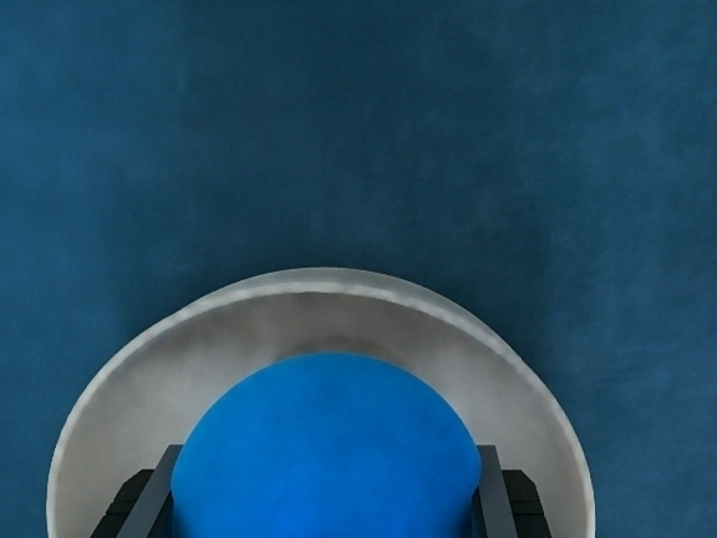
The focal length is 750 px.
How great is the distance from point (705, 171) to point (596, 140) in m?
0.030

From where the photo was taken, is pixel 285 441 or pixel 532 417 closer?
pixel 285 441

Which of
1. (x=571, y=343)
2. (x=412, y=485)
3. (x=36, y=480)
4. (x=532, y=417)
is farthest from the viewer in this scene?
(x=36, y=480)

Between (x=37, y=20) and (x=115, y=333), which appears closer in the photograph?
(x=37, y=20)

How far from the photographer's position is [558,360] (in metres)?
0.207

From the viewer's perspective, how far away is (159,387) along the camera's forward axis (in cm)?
18.8

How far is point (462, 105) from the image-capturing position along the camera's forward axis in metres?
0.187

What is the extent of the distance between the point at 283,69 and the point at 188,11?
26mm

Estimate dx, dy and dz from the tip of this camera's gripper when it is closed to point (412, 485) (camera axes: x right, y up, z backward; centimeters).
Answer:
(1.4, 1.0, 3.0)

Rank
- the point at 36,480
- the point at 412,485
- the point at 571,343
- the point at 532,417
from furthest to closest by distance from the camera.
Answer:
the point at 36,480
the point at 571,343
the point at 532,417
the point at 412,485

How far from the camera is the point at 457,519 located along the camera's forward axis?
0.130 meters

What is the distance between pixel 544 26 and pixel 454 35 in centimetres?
2.2

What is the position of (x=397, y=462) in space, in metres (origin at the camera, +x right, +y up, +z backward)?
(0.007, -0.033, -0.127)

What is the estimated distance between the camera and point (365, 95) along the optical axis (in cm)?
18.7

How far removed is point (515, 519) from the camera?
0.134 meters

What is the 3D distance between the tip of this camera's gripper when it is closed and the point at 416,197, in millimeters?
79

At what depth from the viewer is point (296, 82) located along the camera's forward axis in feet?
0.615

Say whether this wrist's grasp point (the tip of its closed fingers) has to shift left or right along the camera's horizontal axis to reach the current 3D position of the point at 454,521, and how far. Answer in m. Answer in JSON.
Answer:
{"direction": "right", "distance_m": 0.022}

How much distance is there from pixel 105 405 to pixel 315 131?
3.24 inches

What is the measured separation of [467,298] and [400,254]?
2.2cm

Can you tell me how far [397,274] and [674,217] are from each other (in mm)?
75

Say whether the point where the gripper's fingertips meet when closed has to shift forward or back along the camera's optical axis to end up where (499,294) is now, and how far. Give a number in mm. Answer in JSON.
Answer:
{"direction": "forward", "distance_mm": 46}

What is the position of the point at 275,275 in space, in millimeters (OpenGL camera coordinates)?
(-17, -1, -156)

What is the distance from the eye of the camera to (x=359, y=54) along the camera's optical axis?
0.185 metres

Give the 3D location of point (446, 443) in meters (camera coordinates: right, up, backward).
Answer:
(0.016, -0.032, -0.135)

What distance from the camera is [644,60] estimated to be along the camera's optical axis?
0.181m
